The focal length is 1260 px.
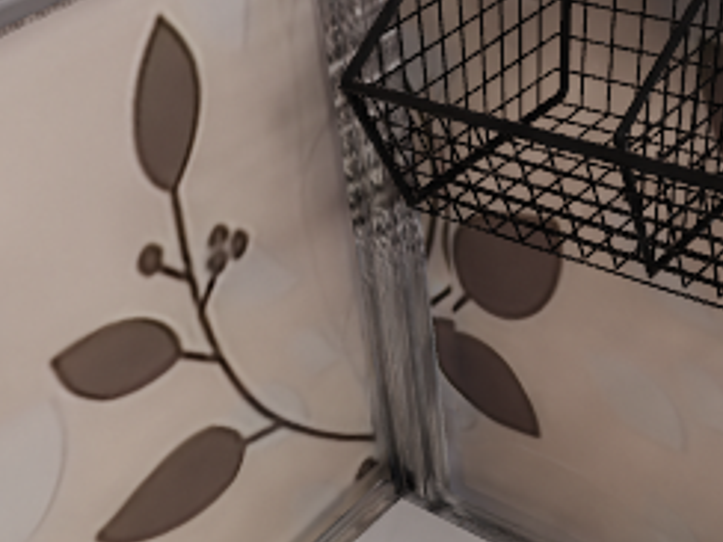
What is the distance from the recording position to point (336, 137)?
0.743m

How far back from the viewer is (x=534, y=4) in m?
0.647

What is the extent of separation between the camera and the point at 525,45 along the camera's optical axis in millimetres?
664

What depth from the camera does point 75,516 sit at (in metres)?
0.664

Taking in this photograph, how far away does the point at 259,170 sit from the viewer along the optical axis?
0.700m

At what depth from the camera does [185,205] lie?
664 mm

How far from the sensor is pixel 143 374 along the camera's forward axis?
674 mm

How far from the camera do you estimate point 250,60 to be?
26.43 inches

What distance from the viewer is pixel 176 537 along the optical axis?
2.397 ft

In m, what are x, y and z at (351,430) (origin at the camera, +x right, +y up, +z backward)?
(-0.006, -0.108, -0.839)

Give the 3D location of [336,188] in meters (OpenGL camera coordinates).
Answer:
(-0.014, 0.047, -0.756)

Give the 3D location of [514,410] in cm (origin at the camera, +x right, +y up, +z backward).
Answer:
(10.1, -9.2, -81.7)

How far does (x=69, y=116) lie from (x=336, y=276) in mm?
233
